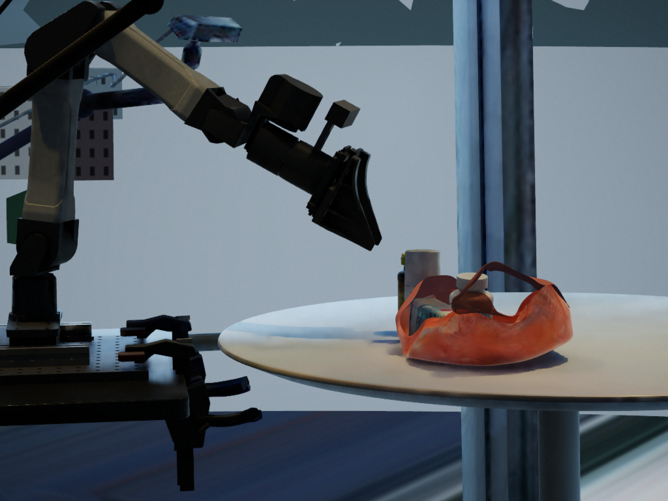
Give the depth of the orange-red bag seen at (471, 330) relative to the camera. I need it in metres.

2.43 metres

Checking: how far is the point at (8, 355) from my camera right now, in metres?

2.69 metres

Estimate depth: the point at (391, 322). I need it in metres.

2.84 metres

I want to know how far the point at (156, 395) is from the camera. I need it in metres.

2.54 metres

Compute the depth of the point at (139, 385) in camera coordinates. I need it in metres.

2.61 metres

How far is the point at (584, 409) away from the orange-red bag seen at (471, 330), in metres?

0.19 metres

